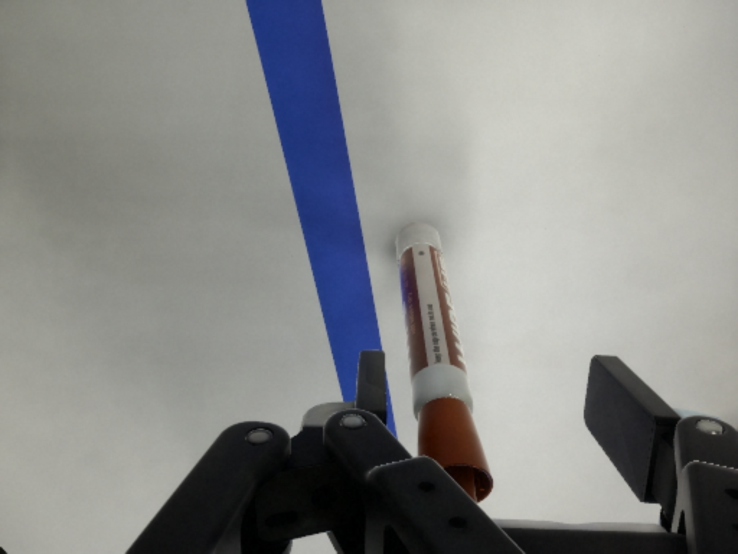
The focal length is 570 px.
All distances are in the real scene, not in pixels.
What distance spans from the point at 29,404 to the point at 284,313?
14.6 centimetres

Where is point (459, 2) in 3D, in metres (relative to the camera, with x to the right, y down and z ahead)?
(0.029, -0.088, 0.183)

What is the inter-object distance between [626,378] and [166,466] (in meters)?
0.261

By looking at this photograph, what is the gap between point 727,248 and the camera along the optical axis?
239mm

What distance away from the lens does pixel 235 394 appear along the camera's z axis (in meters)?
0.286

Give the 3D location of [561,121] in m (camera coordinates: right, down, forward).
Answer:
(0.070, -0.056, 0.207)

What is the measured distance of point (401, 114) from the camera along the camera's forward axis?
0.204 m

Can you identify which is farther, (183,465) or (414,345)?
(183,465)

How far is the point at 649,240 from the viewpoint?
0.775ft

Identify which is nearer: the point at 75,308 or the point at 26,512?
the point at 75,308

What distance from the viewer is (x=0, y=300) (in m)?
0.250

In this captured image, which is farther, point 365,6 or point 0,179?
point 0,179

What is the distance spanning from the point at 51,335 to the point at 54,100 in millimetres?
114

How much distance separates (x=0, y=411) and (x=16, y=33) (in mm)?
195

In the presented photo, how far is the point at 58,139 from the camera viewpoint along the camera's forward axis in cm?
20.8

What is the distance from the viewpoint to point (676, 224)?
0.232 m

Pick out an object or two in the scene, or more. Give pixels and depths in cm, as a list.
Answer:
- brown marker (443, 365): 16.3 cm

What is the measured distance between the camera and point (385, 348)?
0.883 ft
